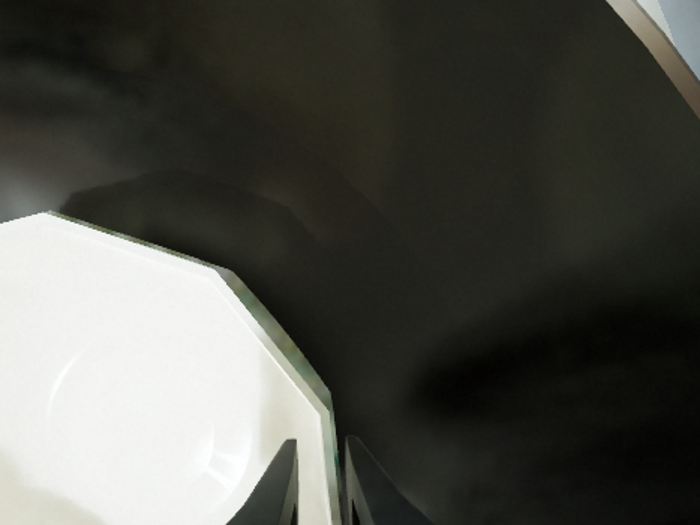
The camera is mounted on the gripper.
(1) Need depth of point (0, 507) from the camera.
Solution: Around 10.5 centimetres.
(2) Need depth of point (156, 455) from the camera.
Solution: Around 11.6 centimetres.
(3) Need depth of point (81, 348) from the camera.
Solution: Around 11.8 centimetres.
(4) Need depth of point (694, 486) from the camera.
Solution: Around 6.9 centimetres.
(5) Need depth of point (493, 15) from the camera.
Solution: Around 6.3 centimetres.
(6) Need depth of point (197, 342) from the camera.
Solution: Around 12.1 centimetres.
